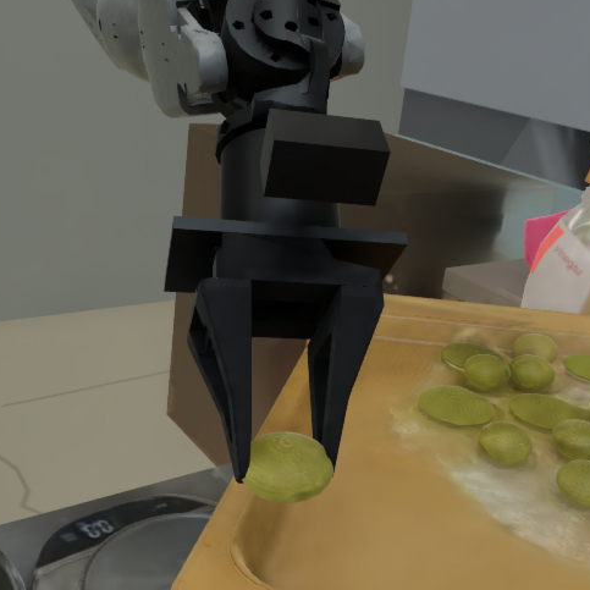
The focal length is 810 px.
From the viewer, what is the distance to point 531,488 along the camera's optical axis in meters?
0.477

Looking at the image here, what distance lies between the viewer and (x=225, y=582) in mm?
348

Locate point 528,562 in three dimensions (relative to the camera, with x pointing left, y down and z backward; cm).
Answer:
(-11.9, 13.5, -41.2)

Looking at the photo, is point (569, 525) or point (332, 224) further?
point (569, 525)

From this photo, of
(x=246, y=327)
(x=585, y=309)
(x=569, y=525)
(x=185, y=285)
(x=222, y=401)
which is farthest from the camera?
(x=585, y=309)

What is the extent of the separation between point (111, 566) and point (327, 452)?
10.82 inches

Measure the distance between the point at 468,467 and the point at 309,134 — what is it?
285mm

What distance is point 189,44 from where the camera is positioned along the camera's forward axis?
0.405 metres

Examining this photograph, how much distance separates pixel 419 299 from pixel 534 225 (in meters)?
0.641

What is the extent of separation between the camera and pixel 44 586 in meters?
0.552

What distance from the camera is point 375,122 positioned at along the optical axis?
0.976 feet

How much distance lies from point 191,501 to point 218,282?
1.201ft

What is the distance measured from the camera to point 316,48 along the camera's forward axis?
375 millimetres

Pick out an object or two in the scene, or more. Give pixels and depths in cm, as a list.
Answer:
- green flat disc (470,411): 54.6 cm
- dough ball (296,459): 32.3 cm

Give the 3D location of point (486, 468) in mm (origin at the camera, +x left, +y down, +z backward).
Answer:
(-118, 106, -494)

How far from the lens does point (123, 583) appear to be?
1.752 ft

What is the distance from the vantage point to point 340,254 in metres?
0.362

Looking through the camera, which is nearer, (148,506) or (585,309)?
(148,506)
